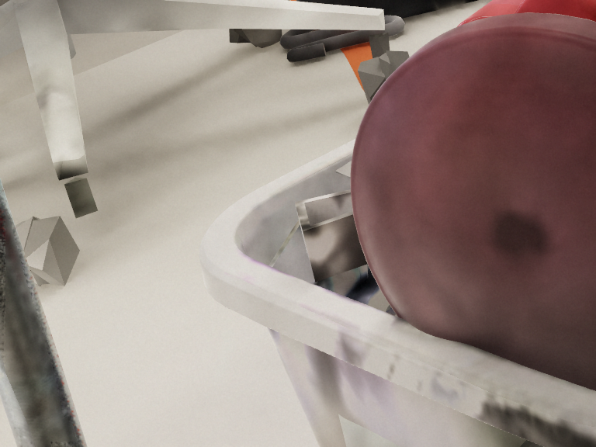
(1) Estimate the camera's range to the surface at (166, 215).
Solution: 1.570 m
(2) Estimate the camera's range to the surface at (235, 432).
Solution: 1.140 m
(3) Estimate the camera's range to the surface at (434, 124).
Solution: 0.544 m
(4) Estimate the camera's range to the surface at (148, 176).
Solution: 1.688 m
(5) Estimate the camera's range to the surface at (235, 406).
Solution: 1.176 m
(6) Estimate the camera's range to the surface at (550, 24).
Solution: 0.522 m
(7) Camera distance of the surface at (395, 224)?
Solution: 0.572 m
